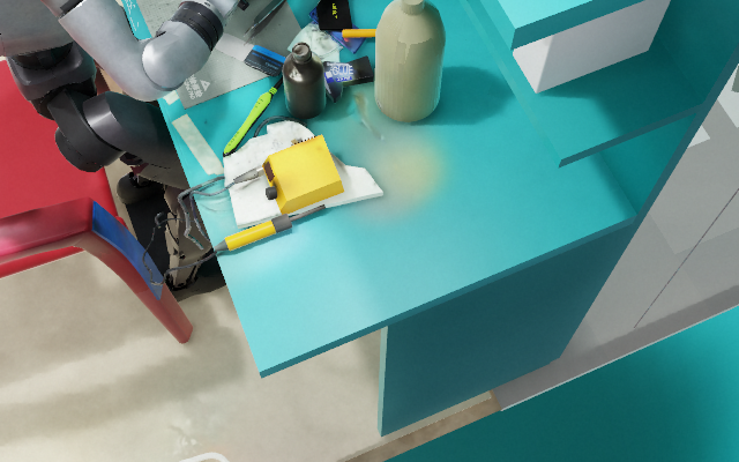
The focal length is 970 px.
<question>Please give distance of the dark bottle @ 295,75 from the spot at 134,53. In centimetres, please. No need to be exact.</question>
<answer>26 cm.</answer>
<question>Who is nearer to the camera, the dark bottle @ 295,75 or the spot at 152,186?</question>
<answer>The dark bottle @ 295,75.</answer>
<question>In this image, which is closer: the beige bottle @ 403,91 or the spot at 134,53?</question>
<answer>The spot at 134,53.</answer>
